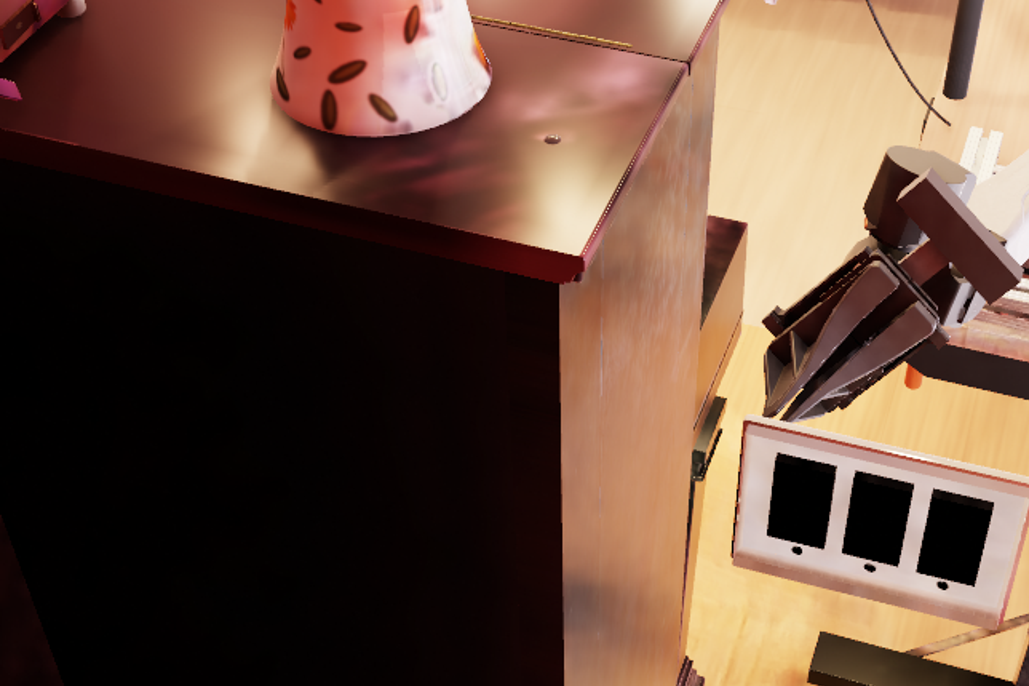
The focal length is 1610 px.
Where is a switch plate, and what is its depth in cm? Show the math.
Pixel: (844, 499)
Edge pixels: (736, 491), (1020, 555)
Size in the image = sqrt((1020 - 736)^2 + (555 - 491)^2) = 291 px
Actual size: about 17.2 cm
Distance from the camera = focal length * actual size / size in the image = 1610 * 17.2 / 291 = 95.2 cm
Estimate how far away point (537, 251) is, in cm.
94.2
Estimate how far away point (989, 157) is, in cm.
181.0
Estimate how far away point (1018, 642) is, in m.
2.335
